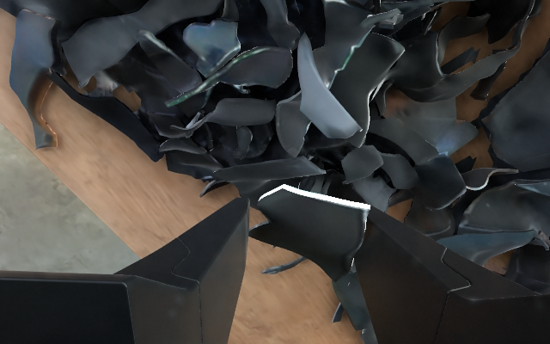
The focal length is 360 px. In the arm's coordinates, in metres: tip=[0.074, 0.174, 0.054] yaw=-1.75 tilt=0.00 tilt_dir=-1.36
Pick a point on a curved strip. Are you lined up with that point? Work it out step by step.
Curved strip: at (26, 46)
Where the gripper would land: (290, 161)
Error right in the picture ~ -0.131 m
Error up in the picture ~ 0.040 m
Picture right, in the arm's axes = (cos(yaw), sin(yaw)) = (cos(-1.75), sin(-1.75)) = (-0.178, -0.984)
Picture up, in the arm's axes = (-sin(yaw), cos(yaw)) = (0.984, -0.178)
Move = error right * picture right + error up * picture up = -0.131 * (-0.178, -0.984) + 0.040 * (0.984, -0.178) = (0.063, 0.122) m
Target = tip + move = (0.074, 0.174) + (0.063, 0.122) = (0.137, 0.296) m
Distance to move = sqrt(0.063**2 + 0.122**2) = 0.137 m
Lined up (within 0.02 m)? 0.137 >= 0.02, so no
